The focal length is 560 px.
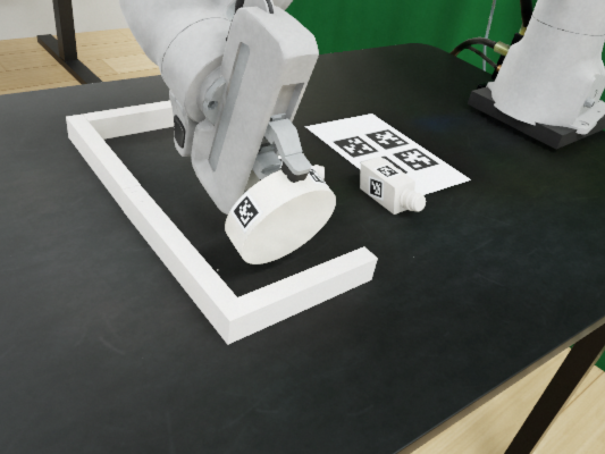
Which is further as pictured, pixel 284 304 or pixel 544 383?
pixel 544 383

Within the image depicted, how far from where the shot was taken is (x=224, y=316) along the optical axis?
1.493 ft

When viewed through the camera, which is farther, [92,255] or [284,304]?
[92,255]

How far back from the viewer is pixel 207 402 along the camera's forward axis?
16.51 inches

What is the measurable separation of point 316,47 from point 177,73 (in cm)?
13.8

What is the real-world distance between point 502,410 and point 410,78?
33.50 inches

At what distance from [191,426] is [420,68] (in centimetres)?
87.0

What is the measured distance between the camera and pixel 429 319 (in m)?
0.53

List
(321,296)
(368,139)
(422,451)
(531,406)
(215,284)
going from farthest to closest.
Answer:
(531,406), (422,451), (368,139), (321,296), (215,284)

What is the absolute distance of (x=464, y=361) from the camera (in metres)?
0.49

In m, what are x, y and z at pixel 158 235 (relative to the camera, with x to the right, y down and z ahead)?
(-0.137, 0.008, 0.525)

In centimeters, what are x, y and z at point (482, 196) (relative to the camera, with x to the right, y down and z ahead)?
(23.4, -3.9, 72.1)

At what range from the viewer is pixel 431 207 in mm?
684

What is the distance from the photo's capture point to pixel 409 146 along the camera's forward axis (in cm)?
80.4

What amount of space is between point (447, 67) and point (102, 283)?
33.37 inches

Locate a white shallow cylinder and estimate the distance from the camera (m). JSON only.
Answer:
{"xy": [262, 209], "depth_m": 0.451}

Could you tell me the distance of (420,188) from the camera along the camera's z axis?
2.343 ft

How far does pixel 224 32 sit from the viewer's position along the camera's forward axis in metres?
0.49
